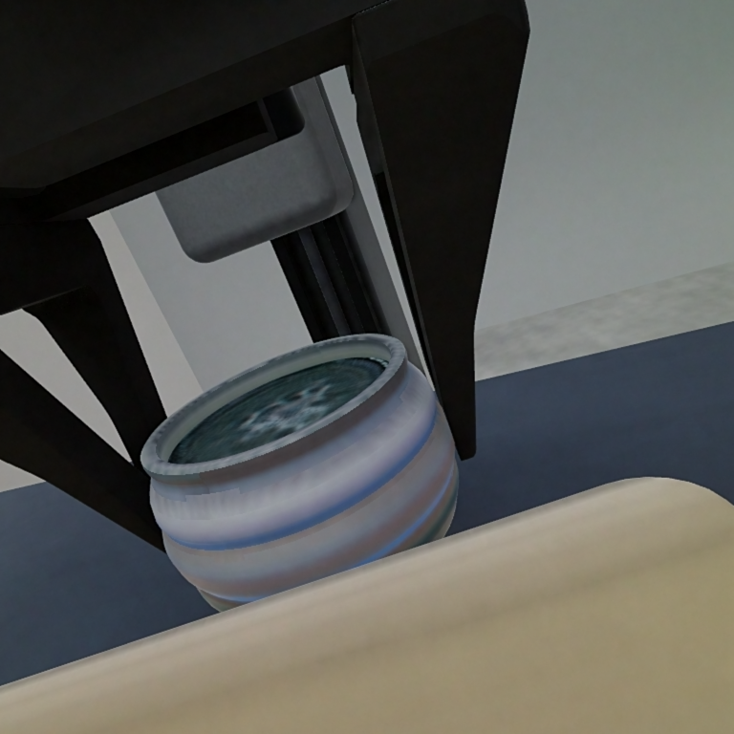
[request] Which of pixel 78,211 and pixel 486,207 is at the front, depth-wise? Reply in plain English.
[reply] The nearer one is pixel 486,207.
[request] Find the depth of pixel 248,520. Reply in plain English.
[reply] Depth: 7.9 cm.
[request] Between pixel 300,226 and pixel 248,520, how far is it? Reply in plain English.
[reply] It's about 41.4 cm.
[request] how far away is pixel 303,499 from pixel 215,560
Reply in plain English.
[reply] Roughly 2.0 cm in a straight line.
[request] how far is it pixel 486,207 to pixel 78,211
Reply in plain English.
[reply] ~9.2 cm
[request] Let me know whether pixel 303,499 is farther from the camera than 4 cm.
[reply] Yep
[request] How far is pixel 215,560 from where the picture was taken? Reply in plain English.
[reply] I'd say 8.4 cm.
